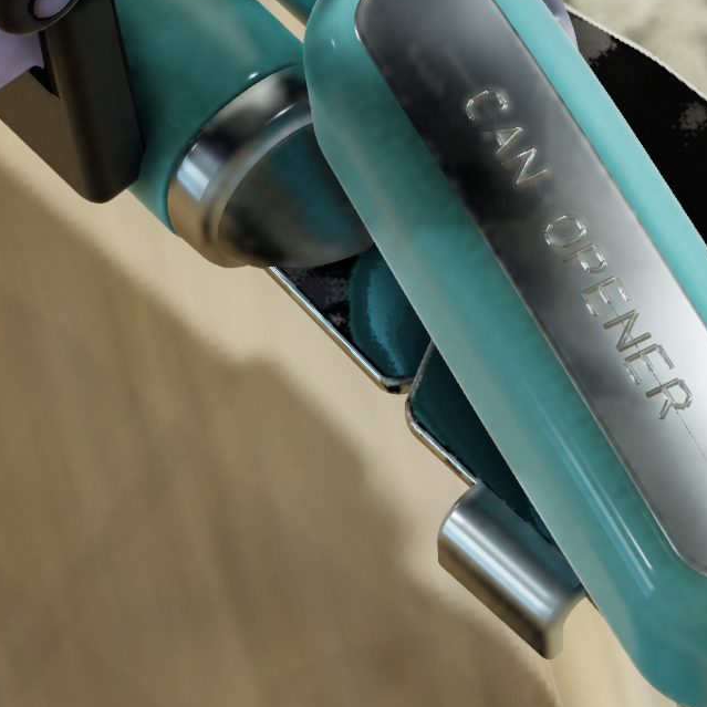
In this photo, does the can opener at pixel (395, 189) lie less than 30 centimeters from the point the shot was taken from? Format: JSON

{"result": false}

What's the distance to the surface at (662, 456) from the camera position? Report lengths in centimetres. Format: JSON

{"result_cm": 51.7}

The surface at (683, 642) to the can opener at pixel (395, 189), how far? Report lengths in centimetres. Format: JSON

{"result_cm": 5.5}

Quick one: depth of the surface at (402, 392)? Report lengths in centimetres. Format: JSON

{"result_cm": 56.6}

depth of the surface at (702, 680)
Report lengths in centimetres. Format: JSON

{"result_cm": 51.6}

